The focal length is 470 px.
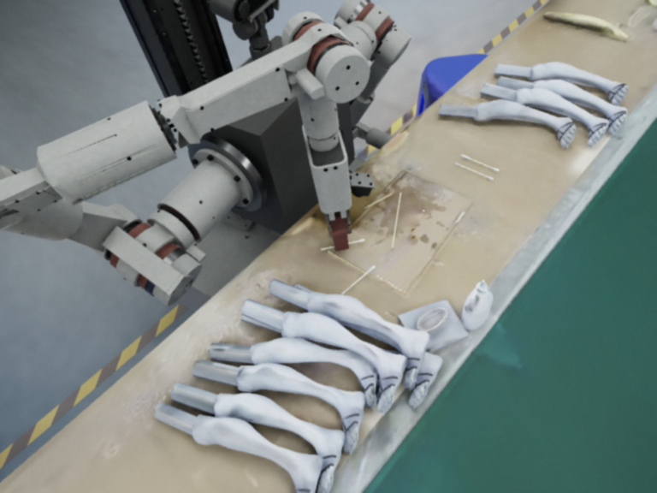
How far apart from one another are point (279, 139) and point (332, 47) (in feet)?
1.42

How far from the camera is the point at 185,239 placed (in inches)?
30.31

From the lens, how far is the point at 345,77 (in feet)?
1.32

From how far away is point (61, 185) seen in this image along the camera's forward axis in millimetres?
373

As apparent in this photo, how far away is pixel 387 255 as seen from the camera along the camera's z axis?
702 mm

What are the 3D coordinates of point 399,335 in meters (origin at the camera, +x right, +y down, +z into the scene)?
(0.085, 0.107, 0.568)

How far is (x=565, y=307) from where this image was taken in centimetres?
62.9

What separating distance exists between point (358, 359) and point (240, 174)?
399mm

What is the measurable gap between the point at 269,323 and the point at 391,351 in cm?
16.0

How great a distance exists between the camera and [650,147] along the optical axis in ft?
2.57

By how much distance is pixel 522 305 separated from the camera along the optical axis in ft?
2.09

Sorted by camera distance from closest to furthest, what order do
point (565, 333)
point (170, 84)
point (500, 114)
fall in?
point (565, 333) → point (500, 114) → point (170, 84)

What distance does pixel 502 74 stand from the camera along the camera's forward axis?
3.009ft

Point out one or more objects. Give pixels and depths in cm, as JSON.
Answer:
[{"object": "white leg model", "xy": [309, 474], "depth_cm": 50.4}, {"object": "stained sheet", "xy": [399, 270], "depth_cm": 68.4}]

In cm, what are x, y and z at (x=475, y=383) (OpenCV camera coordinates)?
(18.2, 16.9, 58.3)

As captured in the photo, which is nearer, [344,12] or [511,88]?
[511,88]

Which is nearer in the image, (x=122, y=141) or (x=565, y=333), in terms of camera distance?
(x=122, y=141)

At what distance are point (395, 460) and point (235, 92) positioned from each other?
16.98 inches
